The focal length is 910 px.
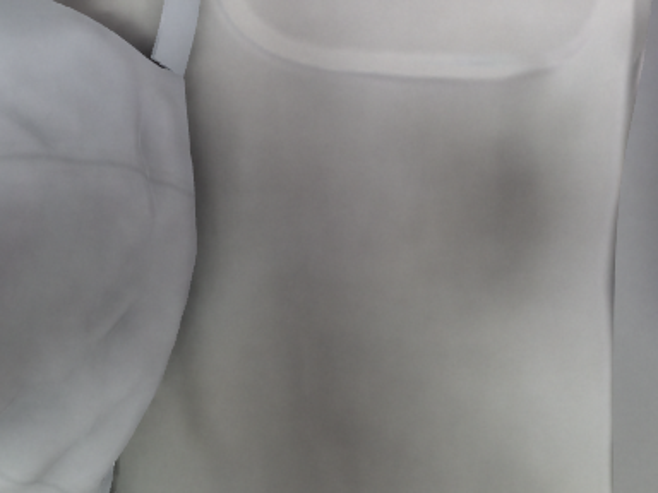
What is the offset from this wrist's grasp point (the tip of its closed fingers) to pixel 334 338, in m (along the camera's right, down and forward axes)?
(0.004, 0.023, 0.217)

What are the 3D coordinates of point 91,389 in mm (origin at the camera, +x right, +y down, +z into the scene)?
(-70, 42, 268)

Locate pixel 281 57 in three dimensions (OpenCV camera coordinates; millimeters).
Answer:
(-17, -70, 335)

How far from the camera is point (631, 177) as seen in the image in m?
0.839

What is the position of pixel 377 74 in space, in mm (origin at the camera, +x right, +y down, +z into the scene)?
(18, -64, 335)

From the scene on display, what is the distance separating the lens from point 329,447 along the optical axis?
0.319 metres

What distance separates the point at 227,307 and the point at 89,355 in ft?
0.226

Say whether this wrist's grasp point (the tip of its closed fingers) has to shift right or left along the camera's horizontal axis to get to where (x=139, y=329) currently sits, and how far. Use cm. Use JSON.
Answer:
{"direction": "left", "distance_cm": 5.7}

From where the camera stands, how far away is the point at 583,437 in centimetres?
32.1

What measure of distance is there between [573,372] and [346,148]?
0.115m

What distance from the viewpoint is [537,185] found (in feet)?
1.086

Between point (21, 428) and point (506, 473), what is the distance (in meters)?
0.165

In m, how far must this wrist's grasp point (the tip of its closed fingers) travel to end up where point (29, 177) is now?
0.142

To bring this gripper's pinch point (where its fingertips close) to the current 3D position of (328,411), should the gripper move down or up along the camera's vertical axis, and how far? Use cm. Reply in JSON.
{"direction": "down", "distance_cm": 4.9}

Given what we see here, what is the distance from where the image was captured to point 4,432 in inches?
9.89

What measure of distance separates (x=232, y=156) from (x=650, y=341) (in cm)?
60.2

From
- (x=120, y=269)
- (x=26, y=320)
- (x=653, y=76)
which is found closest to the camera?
(x=26, y=320)

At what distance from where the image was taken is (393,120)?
333 mm

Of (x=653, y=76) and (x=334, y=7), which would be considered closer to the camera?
(x=334, y=7)

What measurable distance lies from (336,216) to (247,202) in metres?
0.033

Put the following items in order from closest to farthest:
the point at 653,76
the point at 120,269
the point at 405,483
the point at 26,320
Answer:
the point at 26,320 → the point at 120,269 → the point at 405,483 → the point at 653,76

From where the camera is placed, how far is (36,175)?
22.8 centimetres

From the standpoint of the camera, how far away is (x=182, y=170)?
1.012ft

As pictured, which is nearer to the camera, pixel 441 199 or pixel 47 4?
pixel 47 4

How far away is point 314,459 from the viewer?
0.318 meters

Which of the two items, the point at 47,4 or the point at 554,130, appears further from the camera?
the point at 554,130

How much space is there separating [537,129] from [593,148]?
0.072 feet
